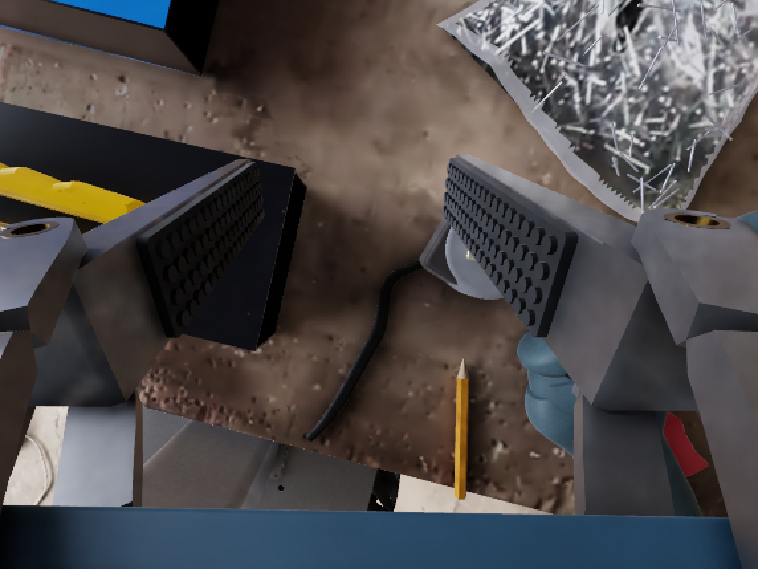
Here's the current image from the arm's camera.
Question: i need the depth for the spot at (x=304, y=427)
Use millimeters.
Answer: 225

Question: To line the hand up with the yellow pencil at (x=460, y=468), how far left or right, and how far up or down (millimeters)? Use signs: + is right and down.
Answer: (69, 173)

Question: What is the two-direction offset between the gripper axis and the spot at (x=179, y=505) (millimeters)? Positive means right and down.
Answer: (-185, 371)

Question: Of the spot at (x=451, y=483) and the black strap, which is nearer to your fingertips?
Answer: black strap

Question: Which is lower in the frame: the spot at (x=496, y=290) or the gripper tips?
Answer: the spot at (x=496, y=290)

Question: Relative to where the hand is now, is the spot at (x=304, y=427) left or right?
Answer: left

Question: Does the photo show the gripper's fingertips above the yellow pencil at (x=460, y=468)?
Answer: yes

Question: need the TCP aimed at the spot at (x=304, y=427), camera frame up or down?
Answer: down

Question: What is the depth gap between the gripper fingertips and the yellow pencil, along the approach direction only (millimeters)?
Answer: 6

